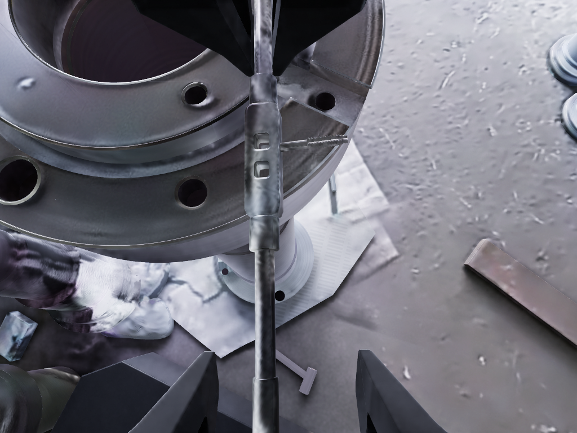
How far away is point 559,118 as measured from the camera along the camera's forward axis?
4.134ft

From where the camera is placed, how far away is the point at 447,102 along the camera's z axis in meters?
1.271

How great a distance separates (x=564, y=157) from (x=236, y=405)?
1162 millimetres

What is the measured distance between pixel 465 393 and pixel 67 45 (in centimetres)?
116.4

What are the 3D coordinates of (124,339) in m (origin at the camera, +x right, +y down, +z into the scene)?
(-0.440, 0.331, 1.104)

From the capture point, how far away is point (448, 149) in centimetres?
123.4

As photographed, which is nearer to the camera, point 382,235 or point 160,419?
point 160,419

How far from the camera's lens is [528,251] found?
116.4cm

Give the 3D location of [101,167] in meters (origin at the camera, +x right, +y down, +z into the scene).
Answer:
(-0.097, -0.026, 0.213)

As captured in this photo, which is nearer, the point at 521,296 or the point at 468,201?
the point at 521,296

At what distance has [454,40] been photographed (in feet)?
4.334

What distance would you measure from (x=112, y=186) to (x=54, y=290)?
74.5cm

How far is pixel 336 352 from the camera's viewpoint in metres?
1.099

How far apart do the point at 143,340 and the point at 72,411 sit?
27.8cm

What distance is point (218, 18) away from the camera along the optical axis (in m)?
0.098

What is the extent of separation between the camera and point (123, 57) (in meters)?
0.323

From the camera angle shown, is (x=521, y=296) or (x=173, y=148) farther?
(x=521, y=296)
